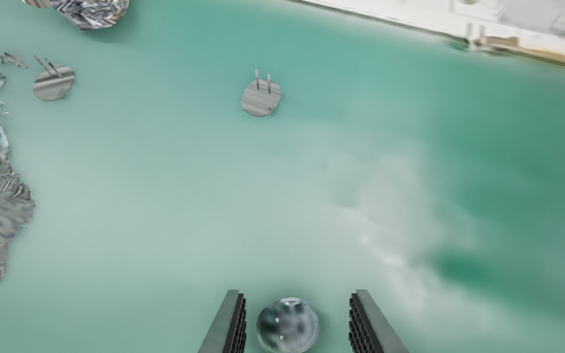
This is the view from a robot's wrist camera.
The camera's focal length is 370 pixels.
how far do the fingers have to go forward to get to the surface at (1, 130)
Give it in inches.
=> 2.7 inches
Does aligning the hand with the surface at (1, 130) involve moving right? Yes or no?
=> No
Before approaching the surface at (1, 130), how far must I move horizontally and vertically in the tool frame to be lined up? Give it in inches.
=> Left 6.5 inches and up 3.0 inches
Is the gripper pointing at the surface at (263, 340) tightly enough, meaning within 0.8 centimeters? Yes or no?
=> No
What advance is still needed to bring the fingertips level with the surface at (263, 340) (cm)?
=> 0.5 centimeters
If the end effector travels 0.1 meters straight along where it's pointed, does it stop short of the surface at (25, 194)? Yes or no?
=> No
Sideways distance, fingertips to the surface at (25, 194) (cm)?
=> Left 14.2 centimeters
